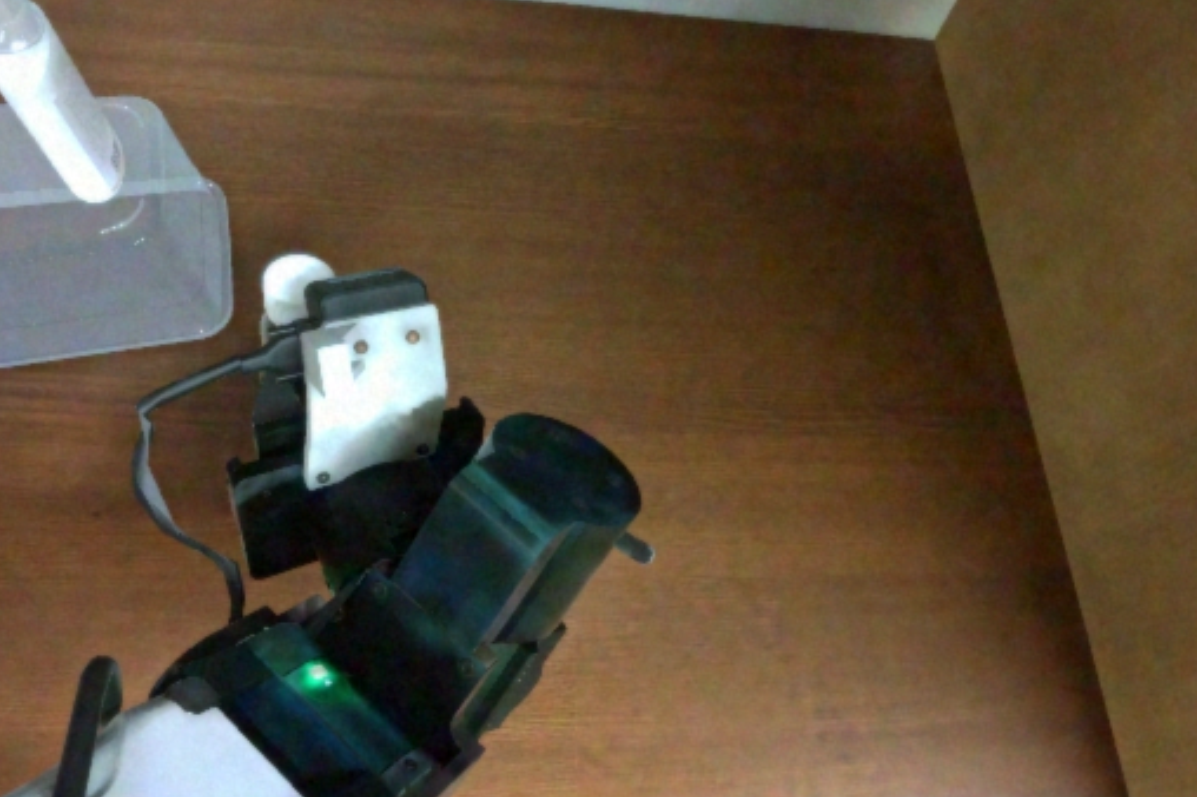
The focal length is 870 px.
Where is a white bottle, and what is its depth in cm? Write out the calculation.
Position in the image: (69, 126)
Edges: (21, 52), (119, 188)
Apparent size = √((119 − 21)² + (188 − 52)²) = 168 px
True size ≈ 9.2 cm
Distance = focal length × true size / apparent size = 870 × 9.2 / 168 = 47.6 cm
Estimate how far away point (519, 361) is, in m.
0.61
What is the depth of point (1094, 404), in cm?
58.9
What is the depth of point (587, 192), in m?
0.69
